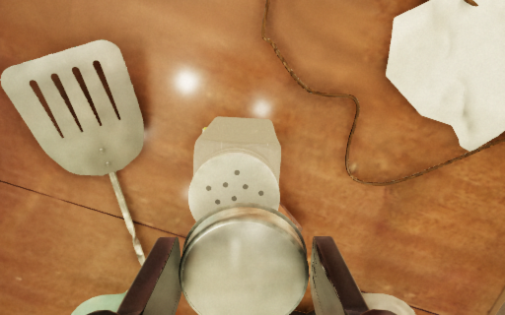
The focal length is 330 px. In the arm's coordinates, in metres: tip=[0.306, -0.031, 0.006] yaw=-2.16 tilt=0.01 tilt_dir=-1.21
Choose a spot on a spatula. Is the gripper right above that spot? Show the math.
Spatula: at (108, 156)
Spot straight below the gripper: (245, 221)
Error right in the picture ~ -0.097 m
Error up in the picture ~ 0.005 m
Picture right, in the arm's axes = (cos(yaw), sin(yaw)) = (cos(-2.16), sin(-2.16)) = (-0.556, -0.831)
Picture up, in the arm's axes = (-sin(yaw), cos(yaw)) = (0.831, -0.556)
Move = error right * picture right + error up * picture up = -0.097 * (-0.556, -0.831) + 0.005 * (0.831, -0.556) = (0.058, 0.078) m
Goal = tip + move = (0.306, -0.031) + (0.058, 0.078) = (0.364, 0.047) m
Distance to move = sqrt(0.058**2 + 0.078**2) = 0.097 m
Lined up (within 0.02 m)? 0.097 >= 0.02, so no
